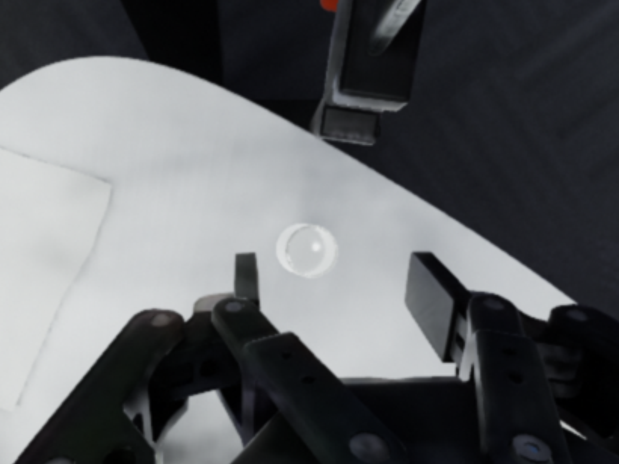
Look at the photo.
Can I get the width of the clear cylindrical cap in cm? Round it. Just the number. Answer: 2
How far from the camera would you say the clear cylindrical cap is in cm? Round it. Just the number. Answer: 20
